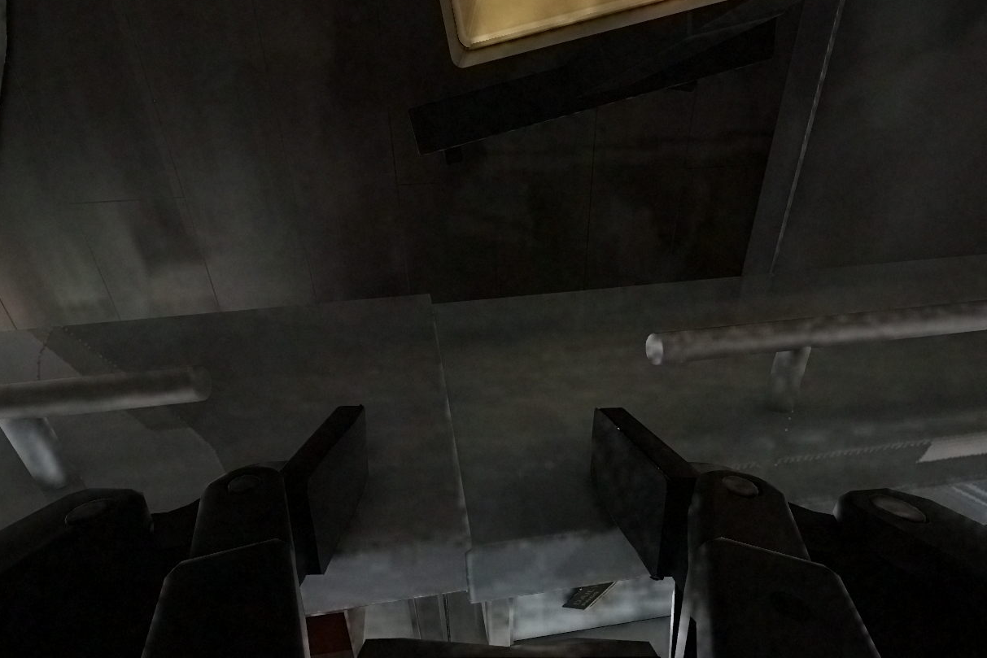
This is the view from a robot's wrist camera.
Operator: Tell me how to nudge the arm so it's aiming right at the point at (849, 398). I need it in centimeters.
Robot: It needs 13.1 centimetres right and 0.0 centimetres up.
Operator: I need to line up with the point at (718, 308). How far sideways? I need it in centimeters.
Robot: Looks like 15.1 centimetres right.
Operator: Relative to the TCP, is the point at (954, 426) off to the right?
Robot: yep
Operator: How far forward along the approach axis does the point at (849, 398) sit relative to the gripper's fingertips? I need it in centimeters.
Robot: The point at (849, 398) is 2.8 centimetres ahead.
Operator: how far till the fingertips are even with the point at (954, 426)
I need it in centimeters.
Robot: 0.8 centimetres from the fingertips.
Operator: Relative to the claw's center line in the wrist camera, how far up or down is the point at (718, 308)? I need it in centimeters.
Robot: That's 1.8 centimetres up, gripper frame.
